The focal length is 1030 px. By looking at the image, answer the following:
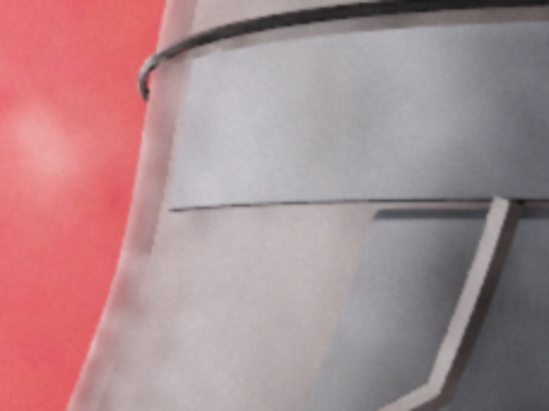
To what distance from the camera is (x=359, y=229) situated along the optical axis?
0.166 feet

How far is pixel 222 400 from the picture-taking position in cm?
5.2

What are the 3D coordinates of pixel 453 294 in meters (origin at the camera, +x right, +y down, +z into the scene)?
(0.009, 0.004, 0.049)

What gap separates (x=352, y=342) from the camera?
0.050 m

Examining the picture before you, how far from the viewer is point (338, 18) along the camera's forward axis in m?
0.050

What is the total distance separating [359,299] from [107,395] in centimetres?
1.7

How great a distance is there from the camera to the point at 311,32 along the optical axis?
0.169ft

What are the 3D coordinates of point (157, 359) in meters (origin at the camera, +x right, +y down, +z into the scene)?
(-0.006, 0.008, 0.055)

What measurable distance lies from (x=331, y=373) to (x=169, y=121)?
1.8 centimetres

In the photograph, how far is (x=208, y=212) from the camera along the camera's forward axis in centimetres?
5.4

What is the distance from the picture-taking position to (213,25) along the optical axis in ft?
0.182

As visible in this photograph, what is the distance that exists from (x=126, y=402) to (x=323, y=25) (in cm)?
2.3

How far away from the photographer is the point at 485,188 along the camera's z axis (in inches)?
1.91

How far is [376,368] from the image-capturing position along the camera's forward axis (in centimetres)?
5.0

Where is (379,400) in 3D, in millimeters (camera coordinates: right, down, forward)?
(5, 9, 50)
